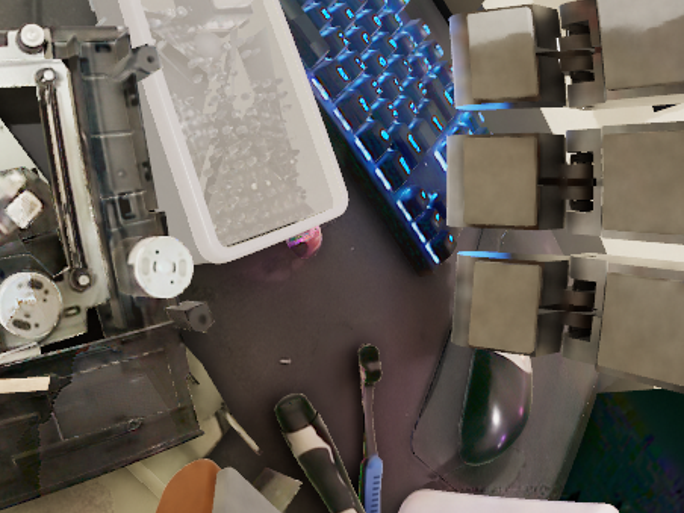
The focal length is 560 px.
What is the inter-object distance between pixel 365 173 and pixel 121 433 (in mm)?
215

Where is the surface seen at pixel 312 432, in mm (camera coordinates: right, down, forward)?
(-14, 91, 279)

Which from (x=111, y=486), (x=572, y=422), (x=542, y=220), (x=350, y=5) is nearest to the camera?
(x=542, y=220)

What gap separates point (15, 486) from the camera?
6.89 inches

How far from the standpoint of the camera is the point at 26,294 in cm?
16.5

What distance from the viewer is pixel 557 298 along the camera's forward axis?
0.161m

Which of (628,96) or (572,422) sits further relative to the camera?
(572,422)

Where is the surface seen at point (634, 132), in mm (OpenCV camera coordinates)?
(80, -31, 134)

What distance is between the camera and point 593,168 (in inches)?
5.98

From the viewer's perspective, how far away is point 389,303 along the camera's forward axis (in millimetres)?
364

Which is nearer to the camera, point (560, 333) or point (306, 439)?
point (560, 333)

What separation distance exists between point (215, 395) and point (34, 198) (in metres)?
0.131

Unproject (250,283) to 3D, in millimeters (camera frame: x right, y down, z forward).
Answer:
(-48, 15, 292)

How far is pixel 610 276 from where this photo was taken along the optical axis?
0.142m

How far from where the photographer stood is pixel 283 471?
289 millimetres

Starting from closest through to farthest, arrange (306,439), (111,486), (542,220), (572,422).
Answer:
(542,220) < (111,486) < (306,439) < (572,422)

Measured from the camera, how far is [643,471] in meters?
0.466

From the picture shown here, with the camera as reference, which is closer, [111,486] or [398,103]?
[111,486]

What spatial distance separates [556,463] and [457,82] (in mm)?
457

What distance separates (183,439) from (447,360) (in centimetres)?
22.0

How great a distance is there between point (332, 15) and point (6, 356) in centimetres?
27.0

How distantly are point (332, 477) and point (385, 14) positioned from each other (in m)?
0.298

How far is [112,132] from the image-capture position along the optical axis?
20.9cm
